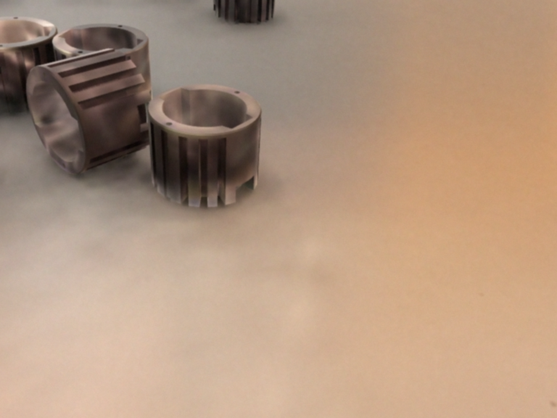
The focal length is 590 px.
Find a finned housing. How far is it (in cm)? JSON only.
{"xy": [215, 149], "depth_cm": 24.9}
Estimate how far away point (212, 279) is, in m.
0.228
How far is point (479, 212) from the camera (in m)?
0.278
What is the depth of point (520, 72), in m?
0.428
